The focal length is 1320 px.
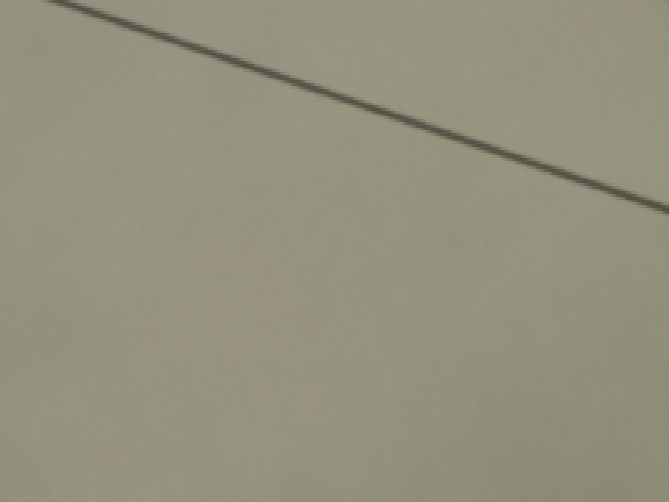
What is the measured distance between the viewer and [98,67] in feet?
1.416

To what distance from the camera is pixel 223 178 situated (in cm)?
41.0

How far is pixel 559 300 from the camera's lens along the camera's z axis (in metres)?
0.393

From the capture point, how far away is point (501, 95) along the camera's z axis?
1.431 feet

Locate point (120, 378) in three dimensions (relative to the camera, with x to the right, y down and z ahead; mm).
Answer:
(-60, 36, 368)

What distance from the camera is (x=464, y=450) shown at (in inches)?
14.32

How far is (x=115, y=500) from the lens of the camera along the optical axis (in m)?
0.347

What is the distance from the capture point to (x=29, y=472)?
350mm

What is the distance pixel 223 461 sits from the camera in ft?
1.169

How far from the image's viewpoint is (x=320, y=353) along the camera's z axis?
1.238 ft
